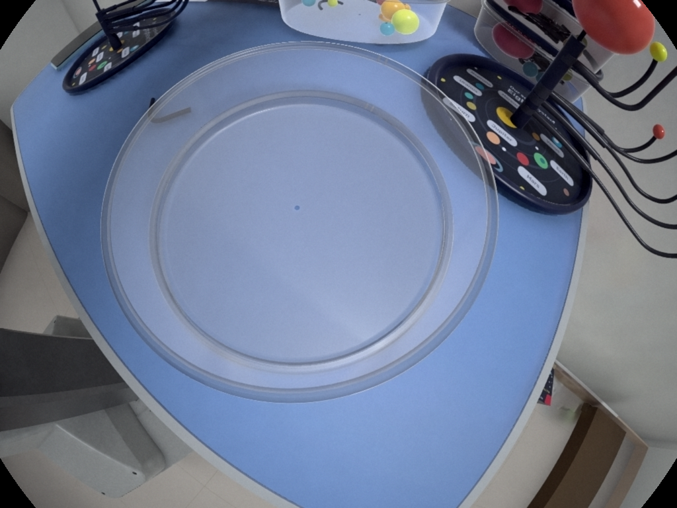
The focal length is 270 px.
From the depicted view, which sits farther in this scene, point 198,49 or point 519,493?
point 519,493

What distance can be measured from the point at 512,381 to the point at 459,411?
2.7cm

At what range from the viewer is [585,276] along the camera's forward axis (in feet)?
1.248

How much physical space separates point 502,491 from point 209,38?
1439 mm

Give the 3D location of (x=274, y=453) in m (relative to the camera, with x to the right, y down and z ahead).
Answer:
(-0.023, 0.071, 0.077)

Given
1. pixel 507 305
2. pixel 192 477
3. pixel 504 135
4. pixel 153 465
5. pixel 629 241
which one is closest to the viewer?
pixel 507 305

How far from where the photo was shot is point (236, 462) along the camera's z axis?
0.244 feet

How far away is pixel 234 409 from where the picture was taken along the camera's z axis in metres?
0.081

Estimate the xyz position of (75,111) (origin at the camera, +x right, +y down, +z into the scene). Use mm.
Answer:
(-203, -110, 117)

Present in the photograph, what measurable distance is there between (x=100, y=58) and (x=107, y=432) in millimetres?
685

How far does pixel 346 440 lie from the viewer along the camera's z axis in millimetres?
80

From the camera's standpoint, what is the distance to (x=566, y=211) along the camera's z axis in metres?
0.106

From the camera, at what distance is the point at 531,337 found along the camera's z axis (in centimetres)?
9.5

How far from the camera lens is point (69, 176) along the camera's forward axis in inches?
4.00

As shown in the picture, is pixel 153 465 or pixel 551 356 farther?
pixel 153 465

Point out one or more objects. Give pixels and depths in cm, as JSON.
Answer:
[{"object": "solar system model", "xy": [530, 135], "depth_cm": 12.7}, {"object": "clear round container", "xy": [213, 211], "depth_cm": 9.9}, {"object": "black round base plate", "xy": [102, 55], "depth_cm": 13.5}]

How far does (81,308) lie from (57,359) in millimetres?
401

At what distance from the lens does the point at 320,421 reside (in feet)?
0.269
